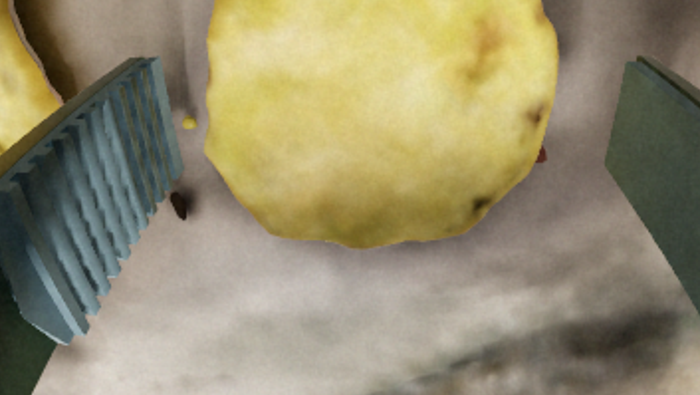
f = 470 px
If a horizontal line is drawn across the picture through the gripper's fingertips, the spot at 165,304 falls below it.
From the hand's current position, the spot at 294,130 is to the left.
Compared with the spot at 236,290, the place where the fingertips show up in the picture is higher.
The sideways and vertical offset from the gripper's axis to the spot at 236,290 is 44 mm left and 57 mm down.
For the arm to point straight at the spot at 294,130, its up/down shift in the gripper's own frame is 7 mm down.
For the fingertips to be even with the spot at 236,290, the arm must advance 11 mm.
